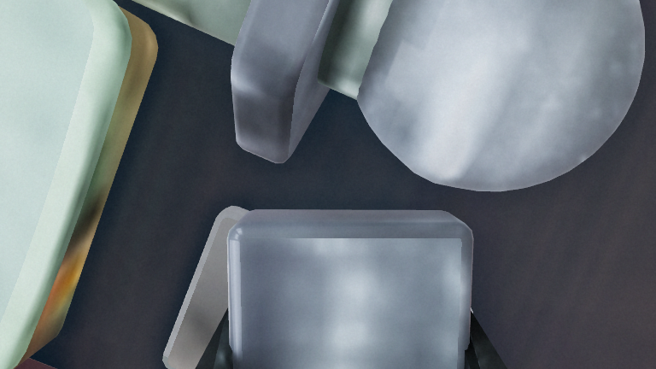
Q: From this vantage point, how far off is the spot at column 8, row 71? Use a full sentence.
A: The spot at column 8, row 71 sits 4.9 in from the camera.
Q: Determine whether the spot at column 238, row 318 is positioned at a distance of less than 6 in from the camera. Yes or no?
A: Yes.
Q: If I'm looking through this camera, how far away is the spot at column 30, row 139? Use a full sentence.
A: From where the picture was taken, the spot at column 30, row 139 is about 5.0 in away.
Q: does the spot at column 243, row 330 sit further than 6 in away from the lens
Yes or no?
A: No.
Q: What's the as-the-crow-flies distance from the spot at column 30, row 139 to the spot at column 8, row 71? Use a full sentence.
A: Measured in 3D, the distance from the spot at column 30, row 139 to the spot at column 8, row 71 is 0.5 in.
Q: In three-dimensional space, how far apart are the spot at column 354, row 281 and the spot at column 243, row 330? Use a full sentence.
A: Between the spot at column 354, row 281 and the spot at column 243, row 330, the distance is 0.8 in.
Q: How far is the spot at column 235, row 336 from me, looking through this camera? Use a full sentence.
A: The distance between the lens and the spot at column 235, row 336 is 4.7 in.
Q: Depth to the spot at column 348, row 44, please. Use a full sentence.
A: The spot at column 348, row 44 has a depth from the camera of 4.8 in.
